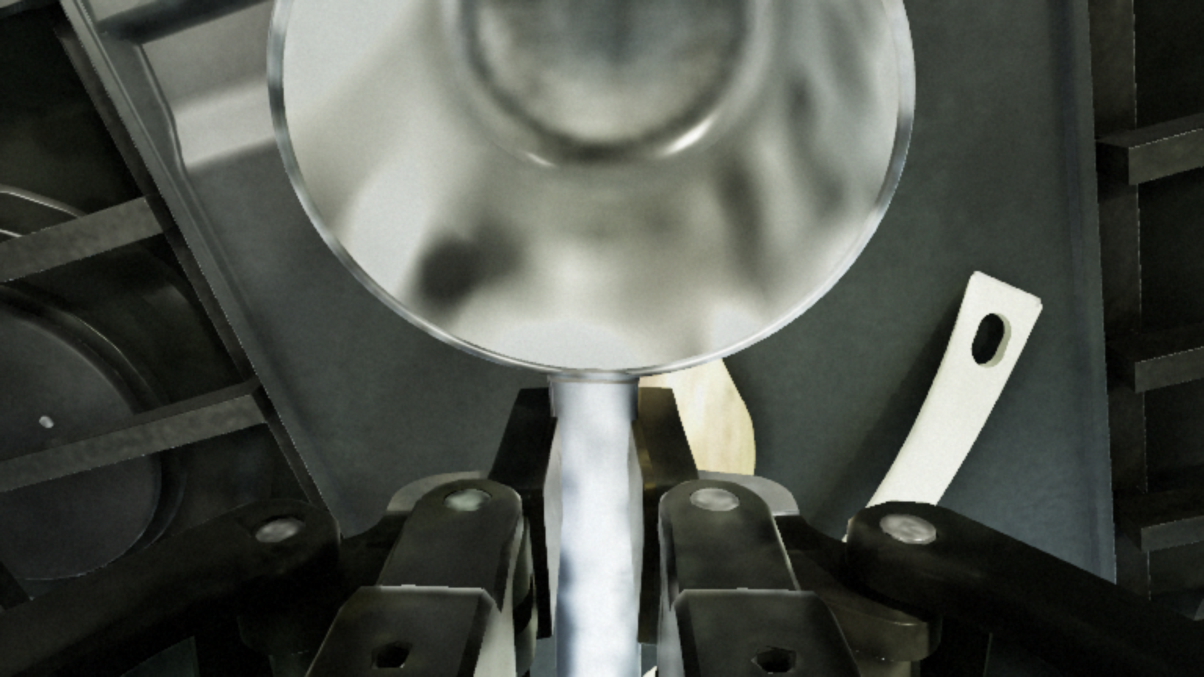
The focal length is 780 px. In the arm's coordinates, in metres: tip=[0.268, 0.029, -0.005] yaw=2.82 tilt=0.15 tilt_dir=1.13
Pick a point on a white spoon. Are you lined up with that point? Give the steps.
White spoon: at (919, 467)
Going straight down, the gripper lands at: (603, 266)
Gap right in the picture ≈ 0.088 m
Gap up in the picture ≈ -0.051 m
Picture right, in the arm's axes = (cos(yaw), sin(yaw)) = (cos(2.82), sin(2.82)) = (-0.949, 0.316)
Picture up, in the arm's axes = (-sin(yaw), cos(yaw)) = (-0.316, -0.949)
Move = gap right * picture right + gap up * picture up = 0.088 * (-0.949, 0.316) + (-0.051) * (-0.316, -0.949) = (-0.067, 0.076) m
Target = tip + move = (0.268, 0.029) + (-0.067, 0.076) = (0.201, 0.105) m
Length of the move = sqrt((-0.067)^2 + 0.076^2) = 0.101 m
Lined up (within 0.02 m)? 0.101 >= 0.02, so no
